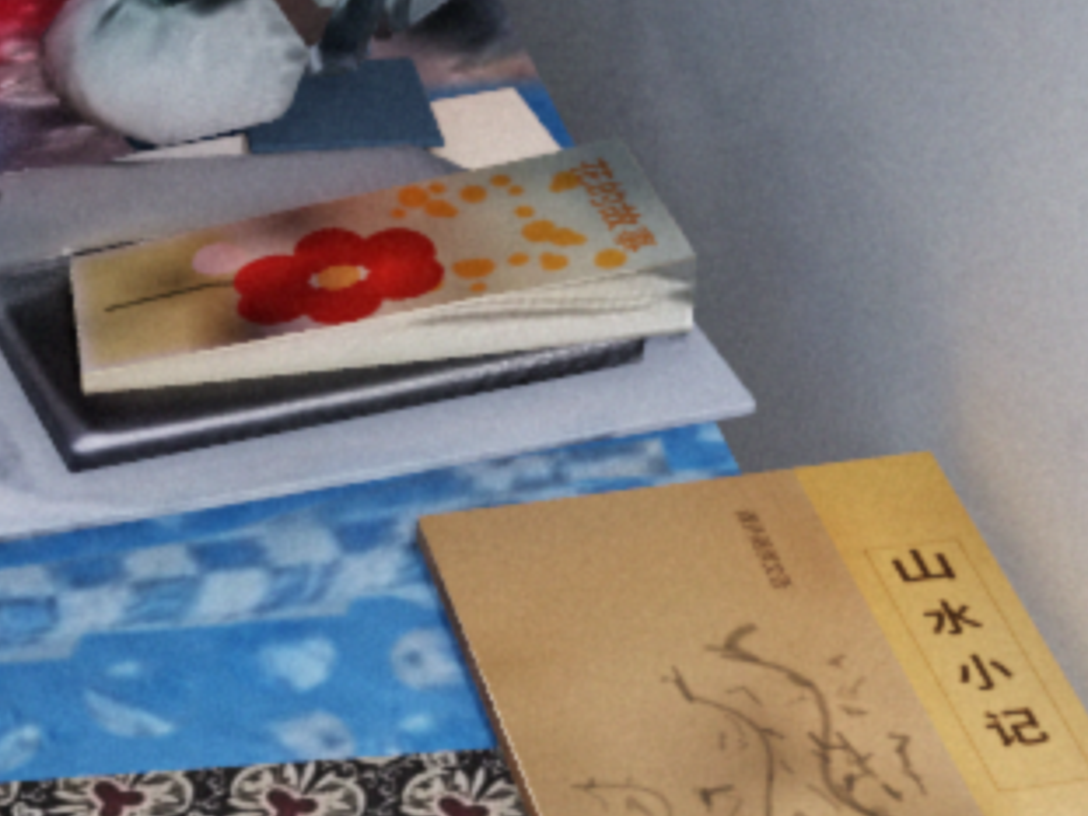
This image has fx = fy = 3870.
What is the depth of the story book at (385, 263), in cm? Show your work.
True span: about 20.3 cm
Endpoints: (73, 296), (681, 232)
Apparent span = sqrt((681 - 73)^2 + (296 - 232)^2) = 611 px
Distance = focal length * true span / apparent span = 3870 * 20.3 / 611 = 128.6 cm
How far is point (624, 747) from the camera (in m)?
1.121
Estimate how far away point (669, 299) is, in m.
1.285
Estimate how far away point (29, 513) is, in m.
1.210
